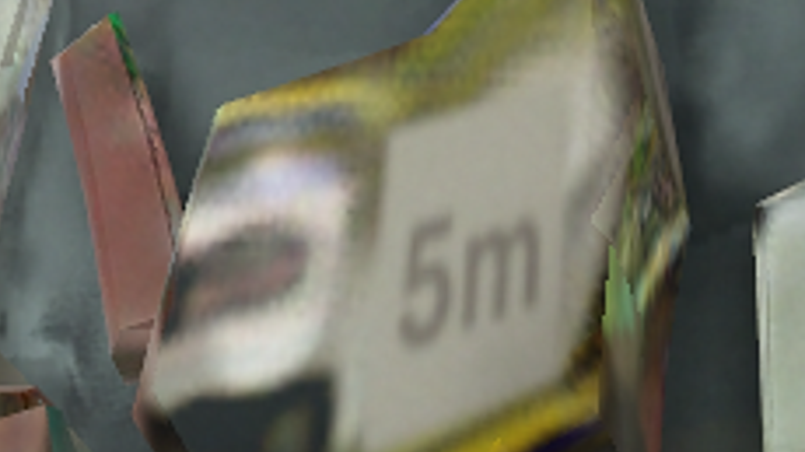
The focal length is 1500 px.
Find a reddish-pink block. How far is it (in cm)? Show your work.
Pixel: (127, 222)
Edges: (88, 205), (174, 187)
Apparent size = sqrt((174 - 88)^2 + (205 - 187)^2) = 88 px
True size ≈ 1.3 cm
Depth = focal length * true size / apparent size = 1500 * 1.3 / 88 = 22.2 cm
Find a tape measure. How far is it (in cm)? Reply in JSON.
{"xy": [425, 261], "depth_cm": 18.4}
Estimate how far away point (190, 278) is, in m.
0.184
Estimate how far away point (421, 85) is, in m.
0.193
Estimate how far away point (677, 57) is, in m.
0.237
